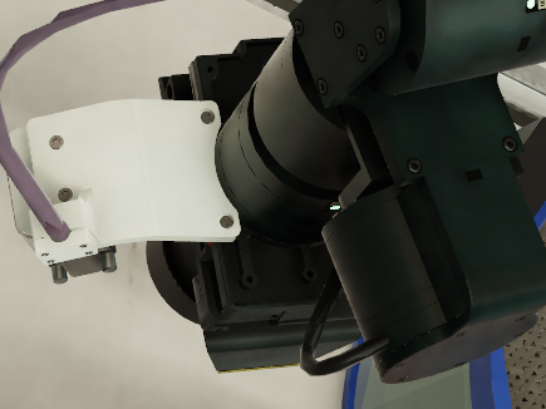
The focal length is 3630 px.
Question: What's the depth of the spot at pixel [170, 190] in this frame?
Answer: 1.28 m

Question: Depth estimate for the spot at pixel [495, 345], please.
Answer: 1.22 m

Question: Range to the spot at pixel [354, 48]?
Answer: 1.15 m

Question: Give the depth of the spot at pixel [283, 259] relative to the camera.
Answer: 1.29 m

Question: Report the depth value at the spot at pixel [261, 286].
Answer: 1.29 m

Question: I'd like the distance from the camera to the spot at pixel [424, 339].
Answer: 1.18 m

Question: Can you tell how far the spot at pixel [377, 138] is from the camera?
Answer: 1.18 m

